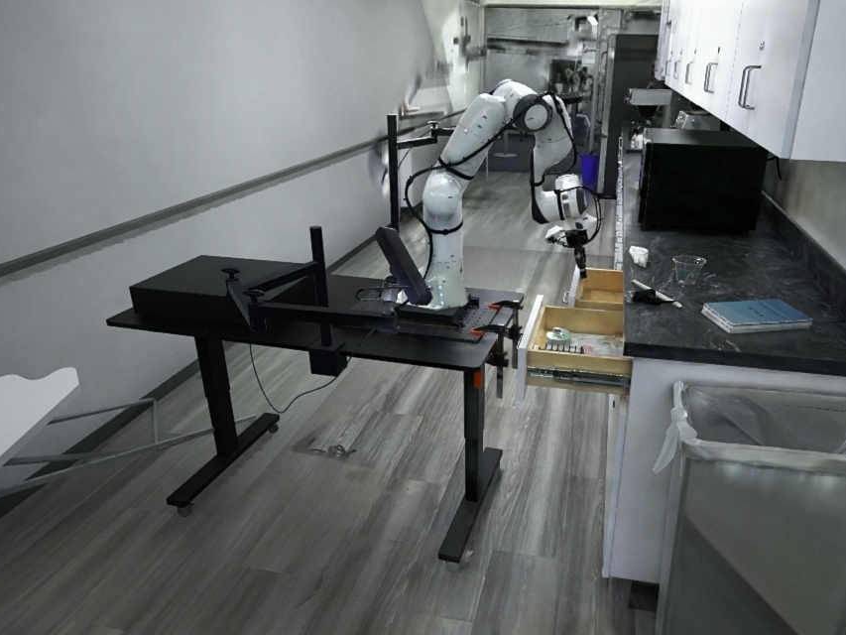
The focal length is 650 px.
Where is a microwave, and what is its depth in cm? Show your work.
Location: (686, 178)
Edge pixels: (639, 175), (763, 184)
Span in pixels = sqrt((763 - 639)^2 + (184 - 175)^2) = 124 px
Real span: about 46.7 cm
Distance = focal length * real span / span in pixels = 650 * 46.7 / 124 = 244.8 cm
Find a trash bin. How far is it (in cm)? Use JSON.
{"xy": [768, 571], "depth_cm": 145.5}
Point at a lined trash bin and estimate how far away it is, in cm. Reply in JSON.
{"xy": [747, 413], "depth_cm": 158.5}
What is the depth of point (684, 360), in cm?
157.7
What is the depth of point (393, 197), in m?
2.19
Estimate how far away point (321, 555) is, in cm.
208.9
